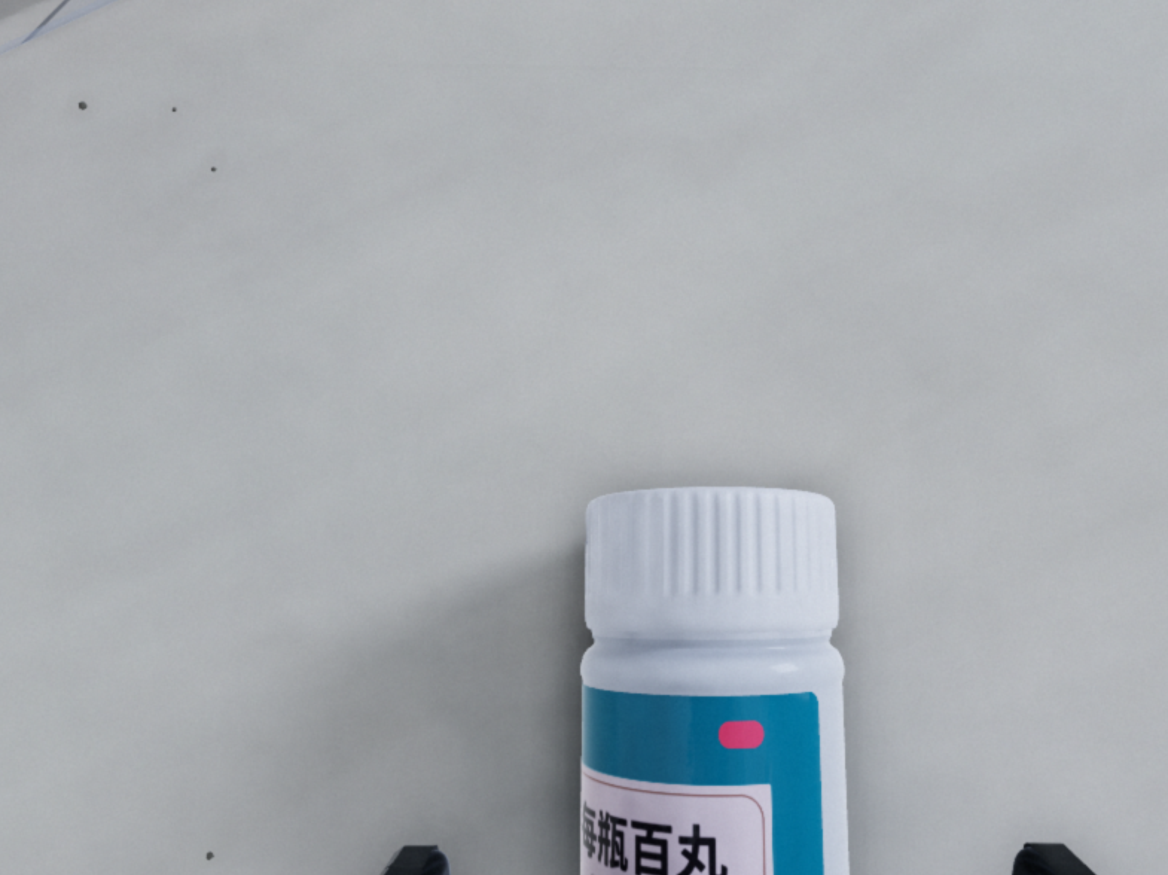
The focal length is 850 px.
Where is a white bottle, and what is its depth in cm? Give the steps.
Position in the image: (725, 786)
Opposite edges: (580, 830), (848, 830)
Apparent size = 848 - 580 = 268 px
True size ≈ 3.4 cm
Distance = focal length × true size / apparent size = 850 × 3.4 / 268 = 10.8 cm
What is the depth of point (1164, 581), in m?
0.137
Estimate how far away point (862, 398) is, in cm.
14.3
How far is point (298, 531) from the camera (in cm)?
14.1
